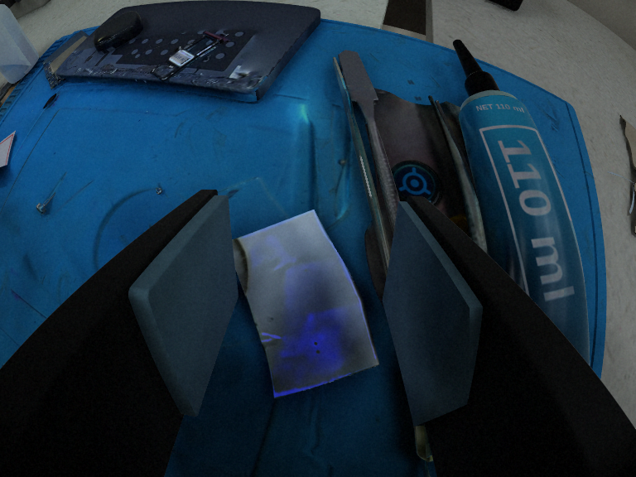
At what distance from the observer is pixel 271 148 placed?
0.339 ft

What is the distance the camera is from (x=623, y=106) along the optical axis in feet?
0.459

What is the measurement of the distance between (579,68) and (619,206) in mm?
136

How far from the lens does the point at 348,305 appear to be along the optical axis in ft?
0.259

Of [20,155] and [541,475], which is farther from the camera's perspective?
[20,155]

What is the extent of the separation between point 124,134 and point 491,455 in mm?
151

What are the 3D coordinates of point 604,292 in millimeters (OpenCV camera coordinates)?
(123, 23, 85)

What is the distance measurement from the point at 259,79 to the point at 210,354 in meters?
0.101

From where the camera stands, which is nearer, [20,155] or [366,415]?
[366,415]

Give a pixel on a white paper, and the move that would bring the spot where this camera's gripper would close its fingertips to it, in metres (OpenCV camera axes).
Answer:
(297,298), offset (-0.004, 0.013, 0.008)

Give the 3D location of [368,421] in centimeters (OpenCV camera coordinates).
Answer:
(1.4, 5.2, 7.4)

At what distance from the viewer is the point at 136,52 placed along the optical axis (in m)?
0.118

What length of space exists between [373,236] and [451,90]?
0.283ft

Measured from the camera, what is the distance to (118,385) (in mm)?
27

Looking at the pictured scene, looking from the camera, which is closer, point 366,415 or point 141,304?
point 141,304

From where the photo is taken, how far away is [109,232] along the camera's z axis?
3.60 inches

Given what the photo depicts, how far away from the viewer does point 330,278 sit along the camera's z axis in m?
0.082

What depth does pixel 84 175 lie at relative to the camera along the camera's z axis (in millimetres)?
100
